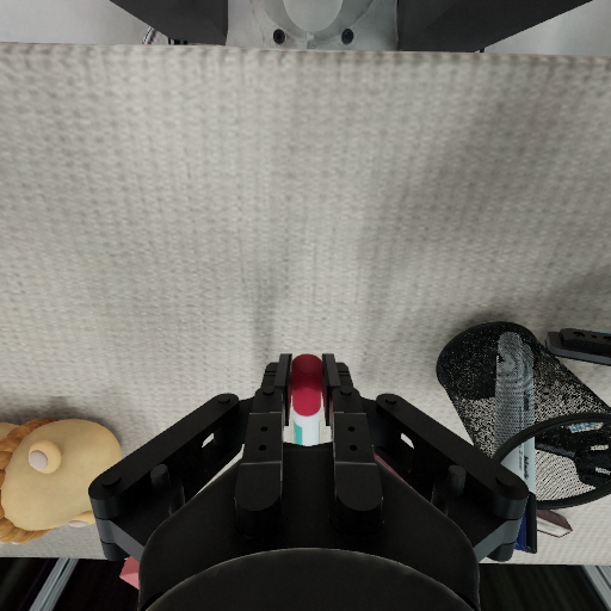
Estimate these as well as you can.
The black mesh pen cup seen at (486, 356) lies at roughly 23.5 centimetres from the camera.
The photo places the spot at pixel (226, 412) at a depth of 12.8 centimetres.
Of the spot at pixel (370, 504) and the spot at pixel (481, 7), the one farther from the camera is the spot at pixel (481, 7).
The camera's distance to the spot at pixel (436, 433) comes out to 11.6 centimetres.
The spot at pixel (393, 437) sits 13.4 centimetres from the camera.
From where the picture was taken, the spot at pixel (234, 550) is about 7.8 centimetres away.
